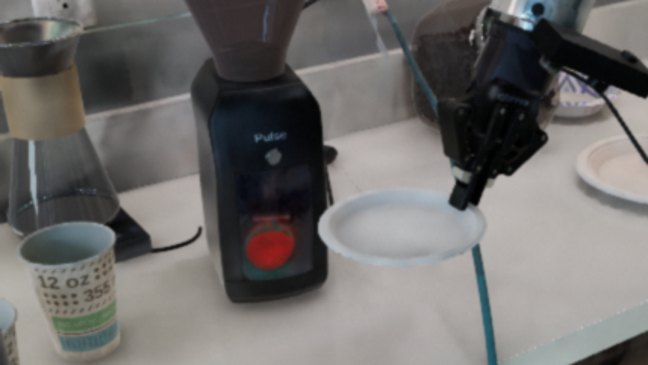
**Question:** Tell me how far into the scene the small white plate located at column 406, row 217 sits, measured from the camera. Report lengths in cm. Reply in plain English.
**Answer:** 94.0 centimetres or so.

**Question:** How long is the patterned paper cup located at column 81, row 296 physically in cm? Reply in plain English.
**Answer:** close to 13.2 centimetres

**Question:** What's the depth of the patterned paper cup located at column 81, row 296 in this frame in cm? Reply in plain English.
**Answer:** Maybe 88.9 centimetres.

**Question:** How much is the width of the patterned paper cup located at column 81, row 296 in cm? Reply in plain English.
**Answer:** I'd estimate 7.2 centimetres.

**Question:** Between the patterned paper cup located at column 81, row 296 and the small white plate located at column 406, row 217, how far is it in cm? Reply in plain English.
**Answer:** approx 31.2 centimetres

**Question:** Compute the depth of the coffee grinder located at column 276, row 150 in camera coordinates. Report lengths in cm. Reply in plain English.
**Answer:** 93.3 centimetres from the camera.

